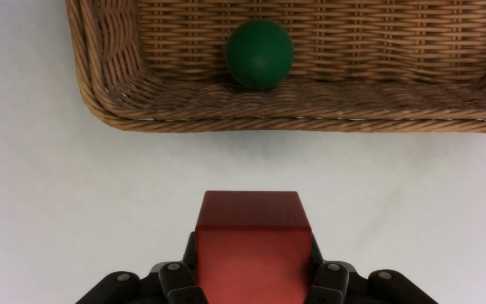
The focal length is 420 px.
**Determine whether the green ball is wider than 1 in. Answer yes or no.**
yes

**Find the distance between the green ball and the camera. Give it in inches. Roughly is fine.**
The depth is 10 in.

